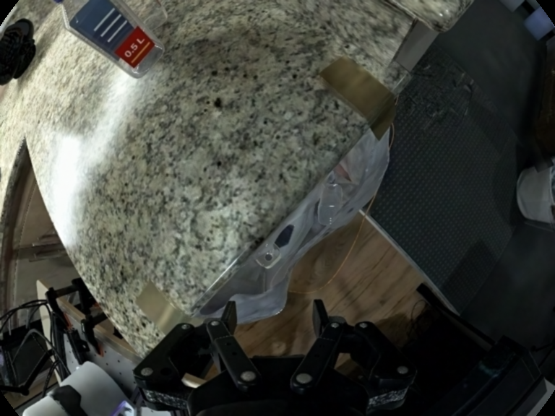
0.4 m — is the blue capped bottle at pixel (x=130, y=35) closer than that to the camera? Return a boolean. true
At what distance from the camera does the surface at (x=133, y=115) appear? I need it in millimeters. It's 233 mm away.
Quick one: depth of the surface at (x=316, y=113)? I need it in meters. It's roughly 0.210 m from the lens.
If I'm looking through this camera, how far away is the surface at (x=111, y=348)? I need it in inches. Around 12.4 in.
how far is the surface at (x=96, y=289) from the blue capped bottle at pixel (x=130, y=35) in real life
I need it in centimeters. Looks like 33.1 cm.
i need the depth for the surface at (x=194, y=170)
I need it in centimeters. The depth is 22.2 cm.
